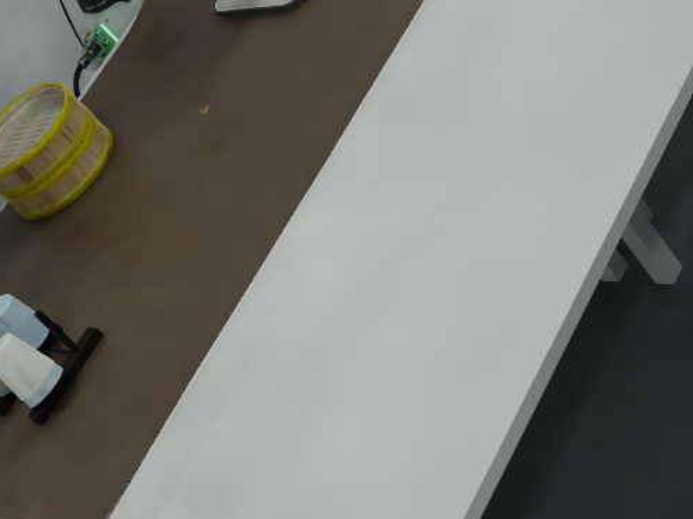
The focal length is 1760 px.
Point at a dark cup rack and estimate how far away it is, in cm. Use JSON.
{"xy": [47, 407], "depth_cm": 267.0}
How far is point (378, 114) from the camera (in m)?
2.692
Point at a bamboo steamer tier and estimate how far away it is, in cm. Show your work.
Position in the image: (62, 191)
Opposite edges: (21, 214), (108, 129)
Apparent size = sqrt((108 - 21)^2 + (214 - 129)^2) = 122 px
Physical size: about 21.8 cm
Distance = focal length * physical size / apparent size = 1760 * 21.8 / 122 = 314.5 cm
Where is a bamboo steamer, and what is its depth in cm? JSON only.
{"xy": [16, 183], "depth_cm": 308.4}
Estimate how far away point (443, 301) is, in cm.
229.3
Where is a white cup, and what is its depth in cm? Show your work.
Position in the image: (18, 357)
Opposite edges: (4, 383), (31, 347)
Apparent size = sqrt((31 - 4)^2 + (383 - 347)^2) = 45 px
Physical size: about 6.7 cm
Distance = focal length * physical size / apparent size = 1760 * 6.7 / 45 = 262.0 cm
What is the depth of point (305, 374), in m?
2.366
